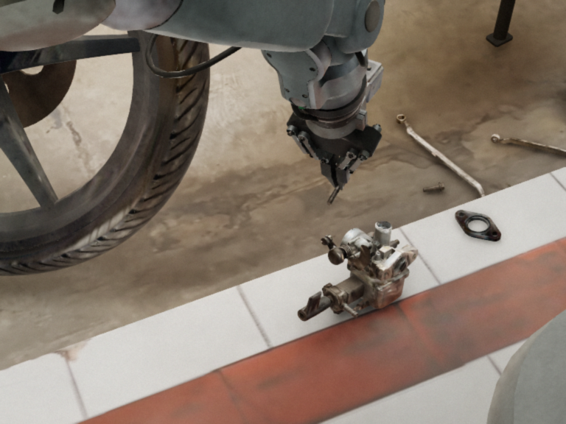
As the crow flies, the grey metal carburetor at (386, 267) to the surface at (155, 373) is 0.3m.
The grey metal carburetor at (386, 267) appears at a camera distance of 1.2m.
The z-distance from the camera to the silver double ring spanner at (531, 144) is 1.4m.
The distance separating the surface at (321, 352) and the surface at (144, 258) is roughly 0.3m.
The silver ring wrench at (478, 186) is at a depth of 1.4m.
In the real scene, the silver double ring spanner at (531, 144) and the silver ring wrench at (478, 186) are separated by 0.1m, point to point.
